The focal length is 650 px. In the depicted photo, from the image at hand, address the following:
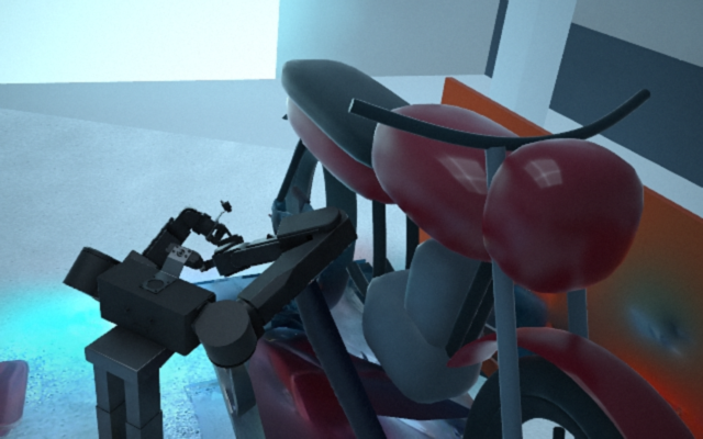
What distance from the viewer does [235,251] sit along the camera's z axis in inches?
65.96

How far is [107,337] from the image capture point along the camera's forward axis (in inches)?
59.41

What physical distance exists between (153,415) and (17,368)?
56.69 inches

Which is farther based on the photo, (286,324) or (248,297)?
(286,324)

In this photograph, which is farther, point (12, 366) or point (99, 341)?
point (12, 366)

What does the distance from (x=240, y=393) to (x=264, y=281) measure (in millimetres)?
475

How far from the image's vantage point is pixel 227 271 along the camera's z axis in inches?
67.18

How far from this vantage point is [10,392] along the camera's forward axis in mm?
2613

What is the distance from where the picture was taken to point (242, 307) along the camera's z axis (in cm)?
146.7

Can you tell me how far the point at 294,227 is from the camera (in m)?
1.610

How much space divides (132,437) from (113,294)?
0.346 metres

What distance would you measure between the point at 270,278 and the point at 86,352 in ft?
1.477

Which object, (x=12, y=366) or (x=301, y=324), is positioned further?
(x=12, y=366)

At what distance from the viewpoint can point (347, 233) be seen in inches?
63.15

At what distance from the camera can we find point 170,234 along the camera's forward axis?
2.019 meters

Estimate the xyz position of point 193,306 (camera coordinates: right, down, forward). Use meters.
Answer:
(-0.354, 0.196, 1.459)

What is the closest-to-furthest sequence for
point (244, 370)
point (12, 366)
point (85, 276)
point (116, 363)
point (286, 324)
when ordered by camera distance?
point (116, 363)
point (85, 276)
point (244, 370)
point (286, 324)
point (12, 366)

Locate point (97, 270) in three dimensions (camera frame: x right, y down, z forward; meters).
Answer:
(-0.614, 0.123, 1.565)

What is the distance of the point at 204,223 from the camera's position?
2049mm

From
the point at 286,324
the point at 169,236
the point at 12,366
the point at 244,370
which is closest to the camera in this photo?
the point at 244,370

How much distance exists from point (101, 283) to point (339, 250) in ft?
1.859

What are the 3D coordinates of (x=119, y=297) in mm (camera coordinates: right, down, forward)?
(-540, 182, 1507)

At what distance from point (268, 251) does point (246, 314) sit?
236 mm
